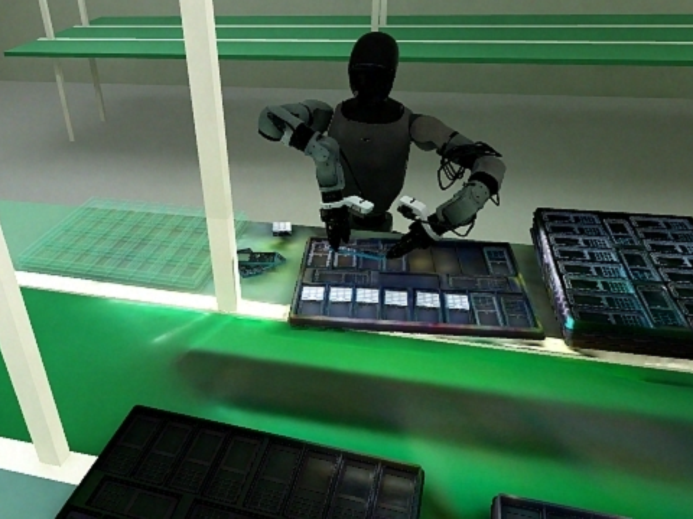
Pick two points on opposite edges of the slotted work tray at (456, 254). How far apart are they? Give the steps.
Physical size ≈ 52.3 cm
Opposite edges: (297, 279), (528, 291)
Size in the image = √((528 - 297)² + (291 - 279)²) = 231 px
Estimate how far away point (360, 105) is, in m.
1.499
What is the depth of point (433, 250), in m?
1.568
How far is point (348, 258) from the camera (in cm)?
155.2
